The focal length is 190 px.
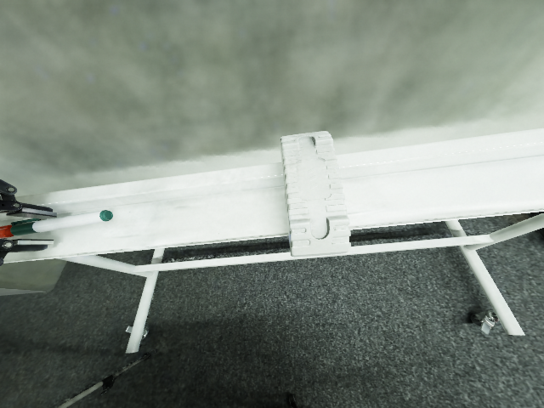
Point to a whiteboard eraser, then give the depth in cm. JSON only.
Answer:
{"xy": [325, 206], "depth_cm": 17.0}

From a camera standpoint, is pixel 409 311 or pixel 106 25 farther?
pixel 409 311

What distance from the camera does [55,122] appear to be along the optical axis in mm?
483

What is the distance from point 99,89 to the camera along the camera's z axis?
1.377ft

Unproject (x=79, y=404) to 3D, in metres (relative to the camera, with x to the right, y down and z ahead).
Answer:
(-0.721, 0.750, 0.703)

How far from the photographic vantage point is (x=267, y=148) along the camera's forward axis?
0.60 metres

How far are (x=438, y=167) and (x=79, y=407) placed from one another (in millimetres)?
1314

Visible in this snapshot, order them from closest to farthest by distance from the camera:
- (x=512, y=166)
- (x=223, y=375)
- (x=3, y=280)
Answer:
(x=512, y=166), (x=223, y=375), (x=3, y=280)

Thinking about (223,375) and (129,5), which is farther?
(223,375)

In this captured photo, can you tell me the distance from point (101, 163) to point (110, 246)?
53.2cm

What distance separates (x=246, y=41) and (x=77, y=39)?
30.6 cm

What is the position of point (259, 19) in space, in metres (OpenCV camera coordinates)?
(-0.022, -0.328, 0.333)

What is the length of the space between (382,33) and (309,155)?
0.37m

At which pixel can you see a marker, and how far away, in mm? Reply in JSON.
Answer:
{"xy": [108, 214], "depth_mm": 272}

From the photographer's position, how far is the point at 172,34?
0.34 meters

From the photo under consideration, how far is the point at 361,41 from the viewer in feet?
1.21

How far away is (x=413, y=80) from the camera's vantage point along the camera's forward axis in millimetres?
441

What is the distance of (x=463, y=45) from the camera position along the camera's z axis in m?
0.39

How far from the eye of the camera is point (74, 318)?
0.86 meters
